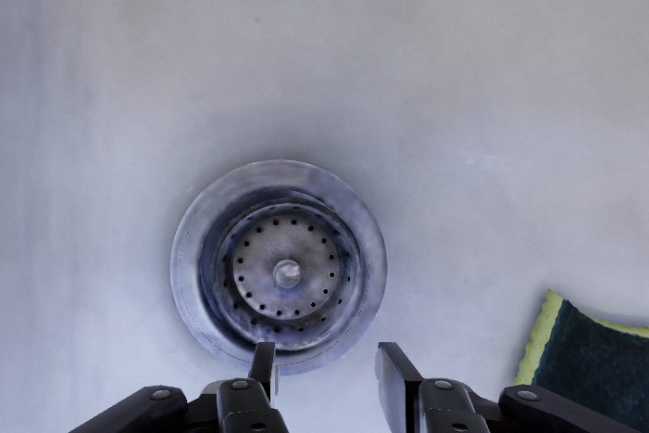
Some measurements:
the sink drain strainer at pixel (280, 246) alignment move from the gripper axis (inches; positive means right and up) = (-0.8, 1.4)
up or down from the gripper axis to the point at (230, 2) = up
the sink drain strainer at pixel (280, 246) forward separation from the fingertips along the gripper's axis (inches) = 3.5
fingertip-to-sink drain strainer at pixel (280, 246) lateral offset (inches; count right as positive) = -0.8
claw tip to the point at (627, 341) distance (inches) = 6.0
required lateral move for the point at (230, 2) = left
